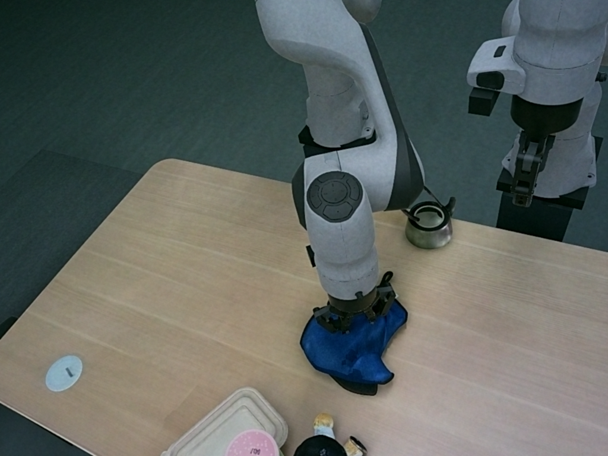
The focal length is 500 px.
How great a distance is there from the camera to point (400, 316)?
0.909 metres

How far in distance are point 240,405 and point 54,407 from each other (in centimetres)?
38.2

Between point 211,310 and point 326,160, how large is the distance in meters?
0.472

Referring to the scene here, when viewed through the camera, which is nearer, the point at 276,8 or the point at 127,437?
the point at 276,8

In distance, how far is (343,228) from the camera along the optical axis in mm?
595

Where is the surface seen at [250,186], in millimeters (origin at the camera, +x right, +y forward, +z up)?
(-132, 1229, 101)

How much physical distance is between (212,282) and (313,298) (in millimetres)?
226

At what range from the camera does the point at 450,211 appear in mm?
1024

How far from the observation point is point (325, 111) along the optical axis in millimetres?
1180

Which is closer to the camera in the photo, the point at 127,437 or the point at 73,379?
the point at 127,437

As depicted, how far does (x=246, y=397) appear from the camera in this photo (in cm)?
81.9

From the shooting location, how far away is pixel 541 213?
106.3cm

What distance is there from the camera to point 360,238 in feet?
2.022

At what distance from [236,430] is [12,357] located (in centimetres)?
54.7

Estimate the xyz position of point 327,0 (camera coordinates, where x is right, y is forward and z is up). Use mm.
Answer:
(29, 623, 283)

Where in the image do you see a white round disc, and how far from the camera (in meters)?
[57,375], 0.975 meters

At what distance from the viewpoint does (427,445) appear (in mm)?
779

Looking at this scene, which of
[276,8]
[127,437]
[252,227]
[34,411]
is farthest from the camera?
[252,227]
